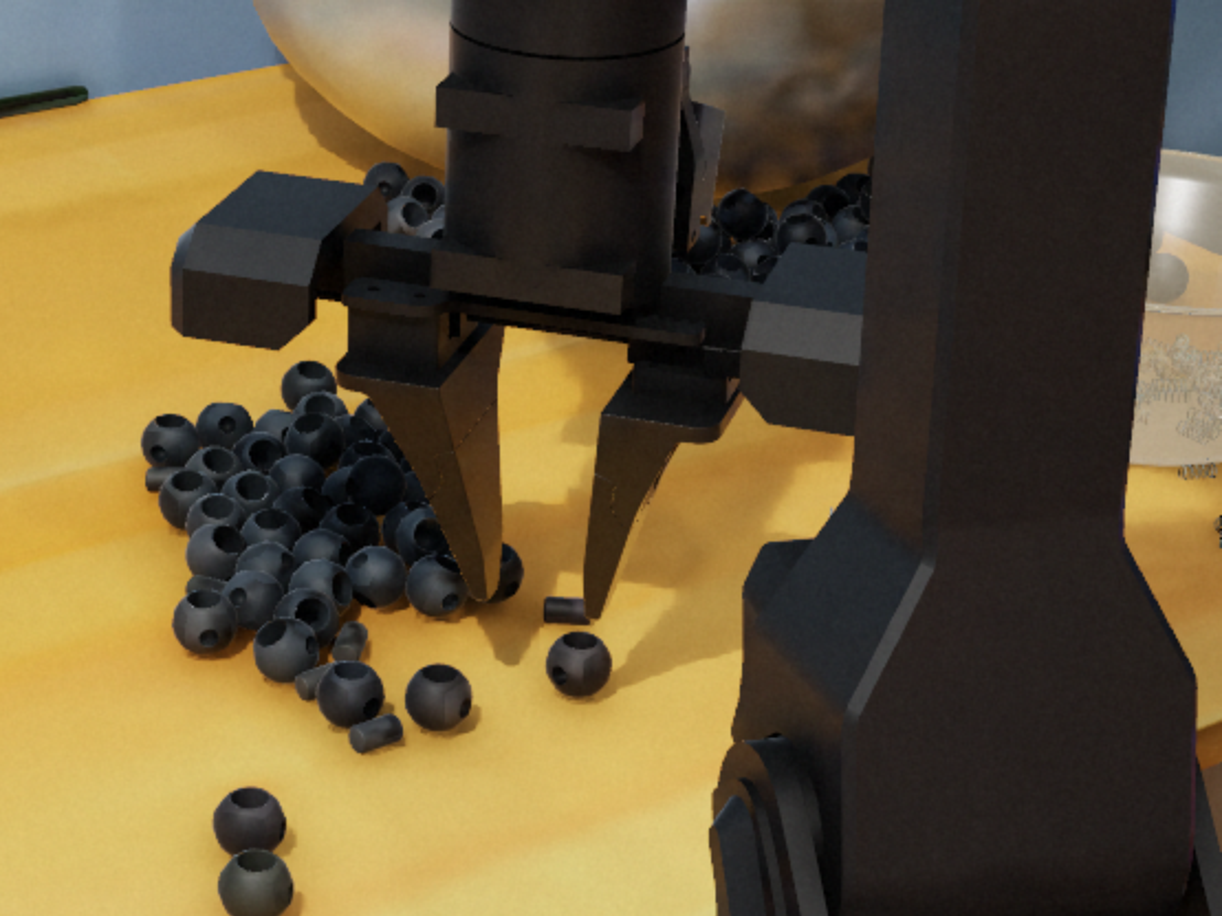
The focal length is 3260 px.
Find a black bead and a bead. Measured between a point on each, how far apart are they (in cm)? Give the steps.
Black bead: pixel (580, 668), depth ≈ 86.6 cm
Bead: pixel (743, 214), depth ≈ 113.6 cm
Offset in the image plane ≈ 15.9 cm
Depth offset = 113.6 − 86.6 = 27.0 cm
Total distance = √(offset in the image plane² + depth offset²) = √(15.9² + 27.0²) = 31.3 cm
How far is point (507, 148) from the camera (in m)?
0.774
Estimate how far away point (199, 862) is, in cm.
79.5
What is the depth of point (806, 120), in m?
1.119
